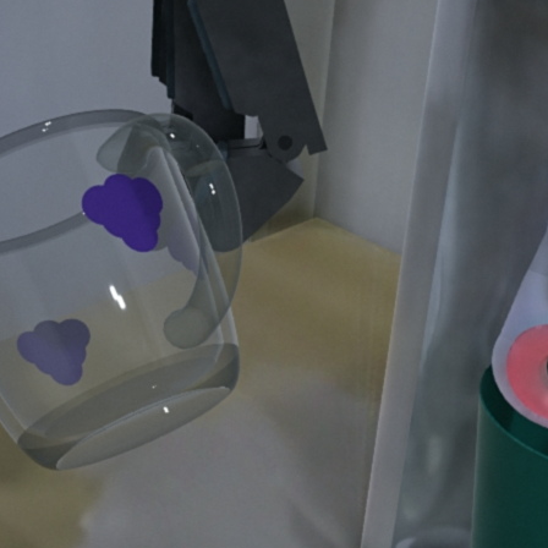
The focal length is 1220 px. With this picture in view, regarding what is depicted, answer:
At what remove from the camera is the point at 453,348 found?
1.520ft

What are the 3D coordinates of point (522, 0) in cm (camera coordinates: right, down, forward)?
(8.0, -8.8, 39.2)

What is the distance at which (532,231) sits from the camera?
440 millimetres

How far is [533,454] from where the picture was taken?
15.06 inches

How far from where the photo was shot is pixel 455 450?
48.8 centimetres

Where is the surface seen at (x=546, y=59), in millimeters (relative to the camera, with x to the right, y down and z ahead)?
(89, -70, 400)

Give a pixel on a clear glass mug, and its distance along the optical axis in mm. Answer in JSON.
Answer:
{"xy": [50, 350], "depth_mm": 286}

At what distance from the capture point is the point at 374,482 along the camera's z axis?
1.669 ft

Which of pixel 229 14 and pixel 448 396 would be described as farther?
pixel 448 396

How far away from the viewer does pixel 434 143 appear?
16.89 inches

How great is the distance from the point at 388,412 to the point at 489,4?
172 mm

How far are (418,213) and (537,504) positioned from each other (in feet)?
0.378

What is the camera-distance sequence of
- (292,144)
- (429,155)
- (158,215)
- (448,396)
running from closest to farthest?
(158,215) → (292,144) → (429,155) → (448,396)

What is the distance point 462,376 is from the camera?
1.547 feet

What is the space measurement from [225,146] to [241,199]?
0.021m

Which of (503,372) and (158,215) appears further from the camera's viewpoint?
(503,372)

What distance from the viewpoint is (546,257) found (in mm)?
390

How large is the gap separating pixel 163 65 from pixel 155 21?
13 millimetres
